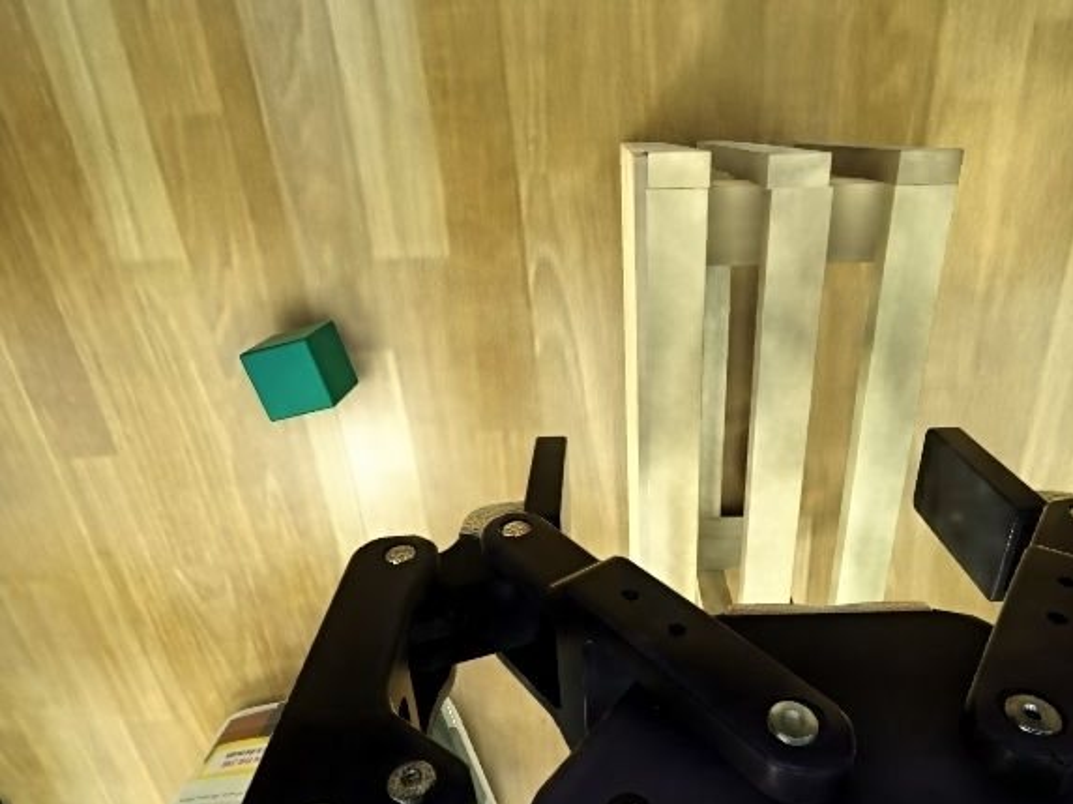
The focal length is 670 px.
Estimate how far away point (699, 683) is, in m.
0.075
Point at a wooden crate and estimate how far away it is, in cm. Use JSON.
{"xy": [684, 529], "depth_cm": 15.5}
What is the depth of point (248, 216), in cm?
23.4
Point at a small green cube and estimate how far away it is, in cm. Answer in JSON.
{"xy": [298, 357], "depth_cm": 22.8}
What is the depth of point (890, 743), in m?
0.076
